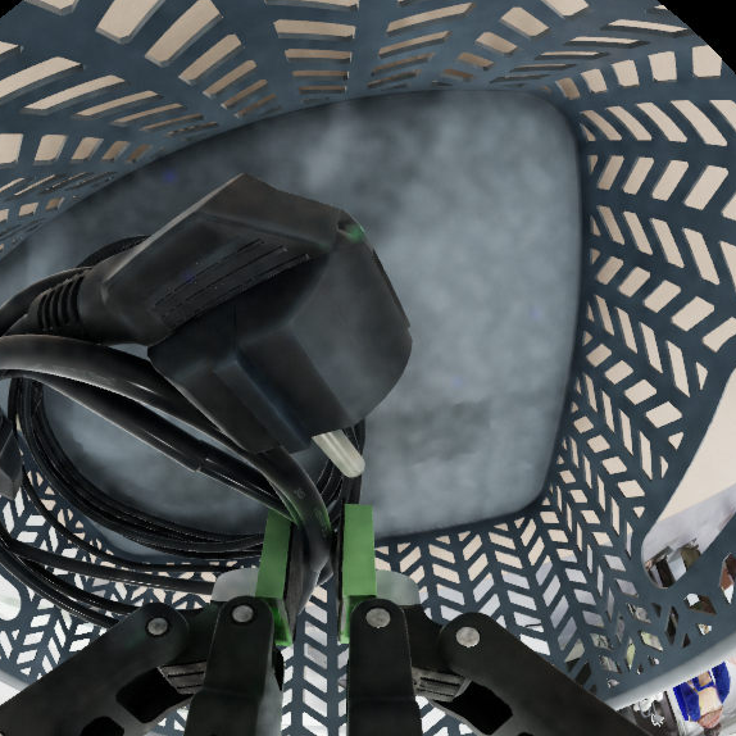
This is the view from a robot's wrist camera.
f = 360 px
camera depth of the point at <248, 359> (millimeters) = 41
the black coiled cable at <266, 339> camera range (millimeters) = 40
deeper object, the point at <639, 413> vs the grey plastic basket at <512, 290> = grey plastic basket at <512, 290>
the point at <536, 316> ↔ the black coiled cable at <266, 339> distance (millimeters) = 116
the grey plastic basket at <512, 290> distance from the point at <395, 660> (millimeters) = 117
